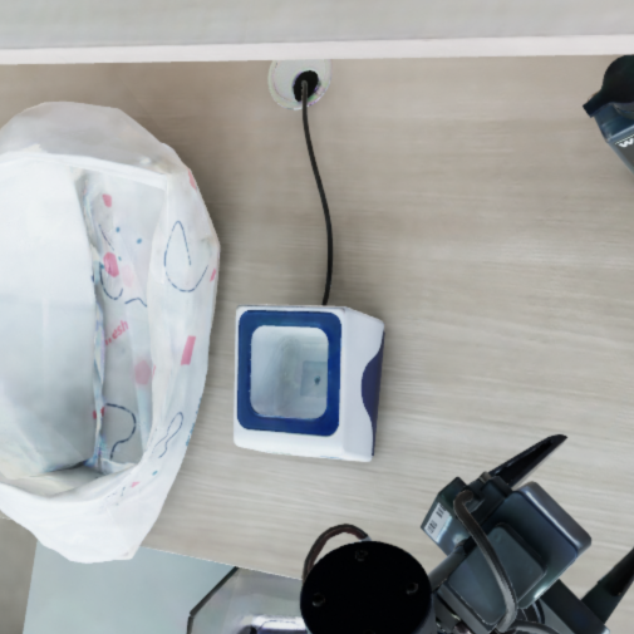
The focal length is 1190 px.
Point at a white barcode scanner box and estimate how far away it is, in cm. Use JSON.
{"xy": [290, 381], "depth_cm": 87.7}
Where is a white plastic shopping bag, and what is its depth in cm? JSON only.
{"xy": [43, 334], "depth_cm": 101.6}
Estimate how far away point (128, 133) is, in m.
0.941
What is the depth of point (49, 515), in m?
0.940
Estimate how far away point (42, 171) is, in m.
0.976
